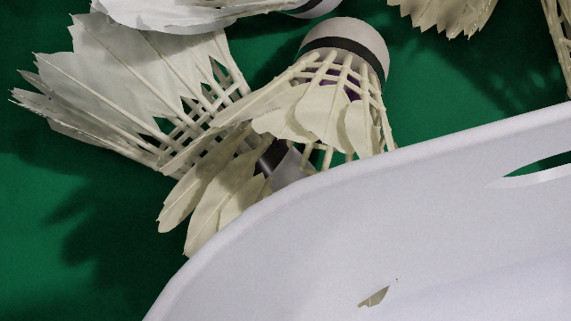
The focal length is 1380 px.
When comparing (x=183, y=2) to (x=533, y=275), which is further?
(x=533, y=275)

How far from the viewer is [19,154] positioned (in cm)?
39.3

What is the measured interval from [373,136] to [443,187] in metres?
0.109

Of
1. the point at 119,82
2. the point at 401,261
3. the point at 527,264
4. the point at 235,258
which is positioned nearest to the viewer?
the point at 235,258

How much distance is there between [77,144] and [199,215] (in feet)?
0.206

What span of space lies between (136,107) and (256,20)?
6.1cm

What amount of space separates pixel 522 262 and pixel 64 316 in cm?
12.9

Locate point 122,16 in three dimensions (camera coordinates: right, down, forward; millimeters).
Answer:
(-39, -35, 332)

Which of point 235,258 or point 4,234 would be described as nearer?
point 235,258

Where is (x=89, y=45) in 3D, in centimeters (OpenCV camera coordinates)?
(-4.9, -2.9, 34.6)

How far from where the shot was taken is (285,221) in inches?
8.22

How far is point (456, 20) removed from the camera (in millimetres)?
392

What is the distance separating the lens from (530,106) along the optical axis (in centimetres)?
40.2

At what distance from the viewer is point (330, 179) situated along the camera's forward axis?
19.8cm

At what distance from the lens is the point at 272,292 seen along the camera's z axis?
251mm

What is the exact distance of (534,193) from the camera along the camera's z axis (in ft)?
0.866

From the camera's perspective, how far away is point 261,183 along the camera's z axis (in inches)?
14.47

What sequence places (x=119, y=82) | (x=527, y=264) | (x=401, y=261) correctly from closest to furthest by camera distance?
(x=401, y=261)
(x=119, y=82)
(x=527, y=264)

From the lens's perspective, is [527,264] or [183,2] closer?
[183,2]

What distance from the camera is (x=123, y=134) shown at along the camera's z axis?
14.34 inches

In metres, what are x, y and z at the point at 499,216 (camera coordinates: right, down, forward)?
(0.044, 0.011, 0.281)

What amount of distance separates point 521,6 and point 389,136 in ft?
0.282

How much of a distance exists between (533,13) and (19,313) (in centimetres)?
17.2
